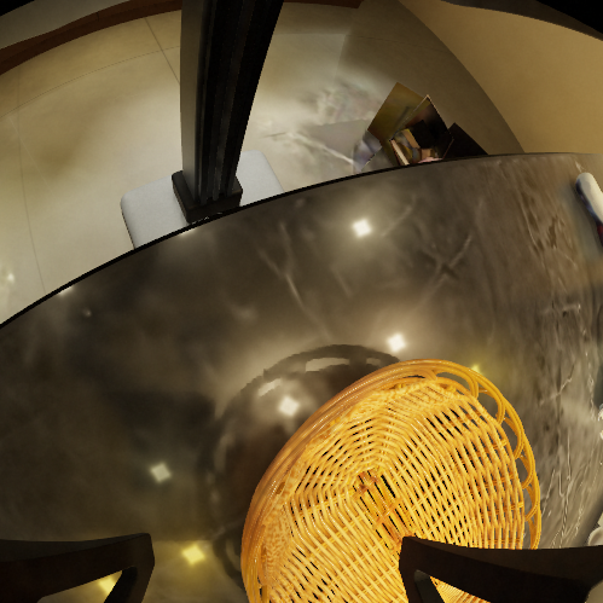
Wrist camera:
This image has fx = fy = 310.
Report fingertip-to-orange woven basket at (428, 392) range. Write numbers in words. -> Nine centimetres
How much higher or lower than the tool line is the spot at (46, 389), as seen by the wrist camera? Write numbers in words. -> Up five centimetres
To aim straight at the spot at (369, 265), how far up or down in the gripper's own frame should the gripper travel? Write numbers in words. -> Up twelve centimetres
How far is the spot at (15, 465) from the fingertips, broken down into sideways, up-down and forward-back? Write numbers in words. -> Left thirteen centimetres, then up one centimetre, then forward two centimetres
